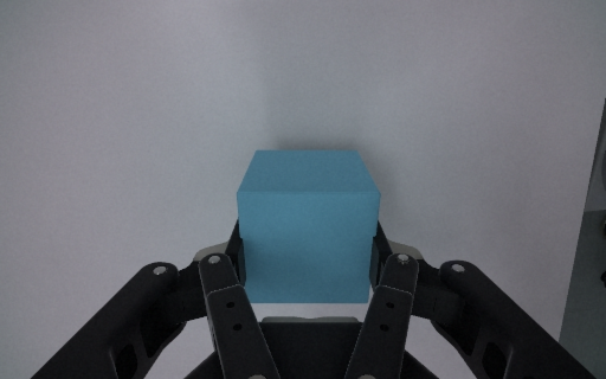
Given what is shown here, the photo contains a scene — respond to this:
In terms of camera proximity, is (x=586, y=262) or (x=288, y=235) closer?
(x=288, y=235)

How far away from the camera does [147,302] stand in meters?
0.10

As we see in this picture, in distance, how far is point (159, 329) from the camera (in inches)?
4.66

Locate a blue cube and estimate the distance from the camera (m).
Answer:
(330, 235), 0.138 m

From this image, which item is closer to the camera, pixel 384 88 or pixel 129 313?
pixel 129 313

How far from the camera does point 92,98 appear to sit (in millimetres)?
203

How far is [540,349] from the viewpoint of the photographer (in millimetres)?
83

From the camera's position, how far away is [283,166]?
0.521 feet

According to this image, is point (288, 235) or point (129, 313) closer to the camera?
point (129, 313)

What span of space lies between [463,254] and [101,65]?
28.7 centimetres

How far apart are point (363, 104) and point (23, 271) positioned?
30.0 cm

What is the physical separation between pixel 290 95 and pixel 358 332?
0.15m

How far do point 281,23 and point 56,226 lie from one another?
0.732ft

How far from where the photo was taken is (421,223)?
0.24 m

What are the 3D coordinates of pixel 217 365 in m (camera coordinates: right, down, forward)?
(-0.022, 0.046, 0.083)

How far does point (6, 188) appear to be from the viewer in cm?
22.9

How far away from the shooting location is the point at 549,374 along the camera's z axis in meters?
0.08

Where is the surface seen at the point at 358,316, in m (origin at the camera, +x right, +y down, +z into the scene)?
(0.049, 0.112, 0.280)
